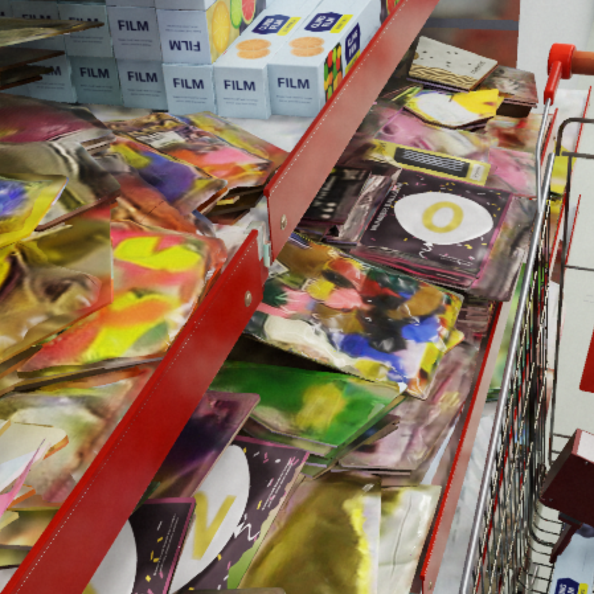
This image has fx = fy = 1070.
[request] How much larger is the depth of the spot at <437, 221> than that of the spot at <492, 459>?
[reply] About 17.7cm
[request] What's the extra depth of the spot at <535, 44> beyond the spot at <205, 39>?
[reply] About 116.6cm
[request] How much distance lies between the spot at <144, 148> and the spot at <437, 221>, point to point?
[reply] About 53.0cm
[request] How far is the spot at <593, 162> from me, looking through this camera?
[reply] About 301.1cm
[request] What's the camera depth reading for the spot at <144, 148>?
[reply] About 75.1cm
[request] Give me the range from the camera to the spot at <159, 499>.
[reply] About 79.1cm
